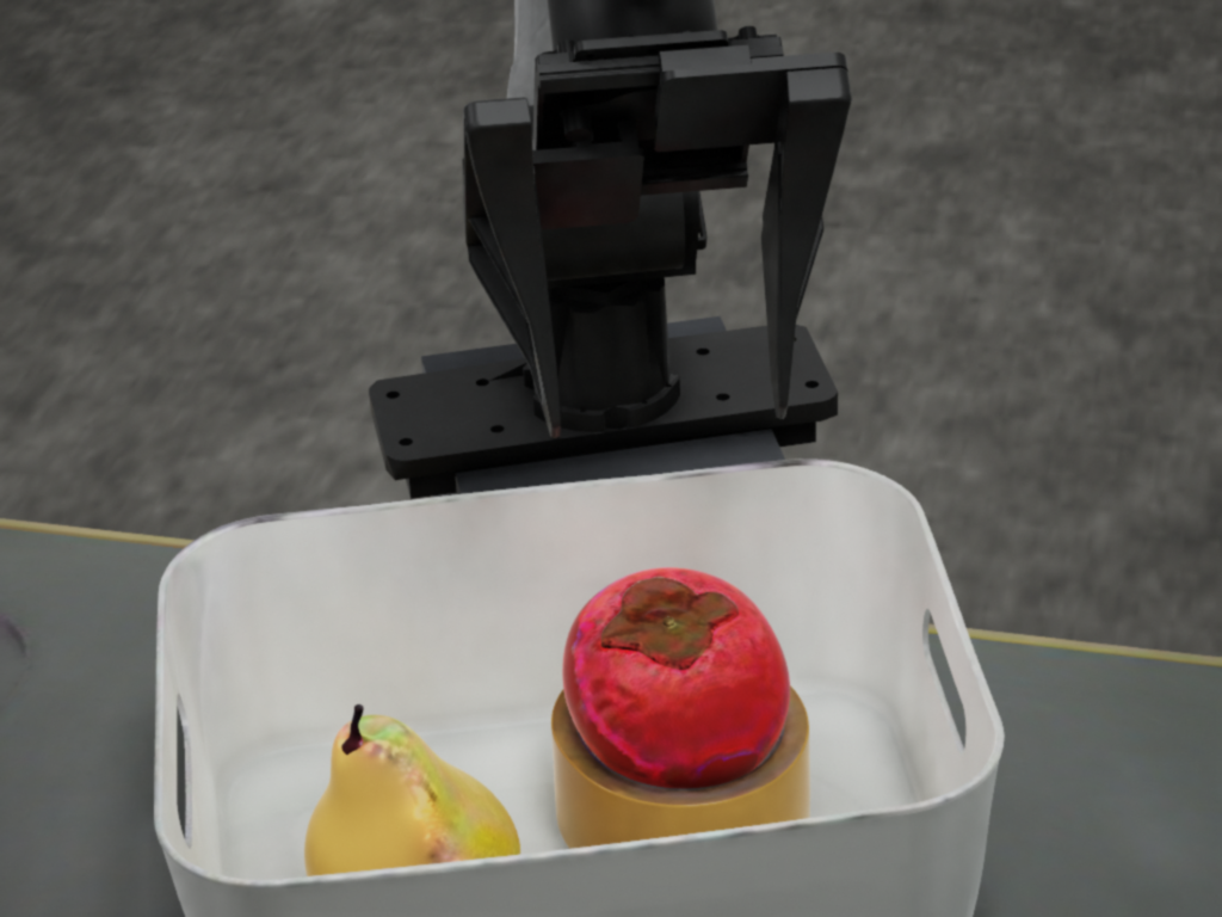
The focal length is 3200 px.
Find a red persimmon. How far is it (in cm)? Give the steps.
Position in the image: (678, 653)
Edge pixels: (562, 678), (789, 678)
Size in the image = 789 - 562 = 227 px
Physical size: about 8.0 cm
Distance from the camera = focal length * physical size / size in the image = 3200 * 8.0 / 227 = 112.8 cm
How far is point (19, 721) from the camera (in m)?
1.238
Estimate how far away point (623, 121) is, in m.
1.081
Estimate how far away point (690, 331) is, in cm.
147.2
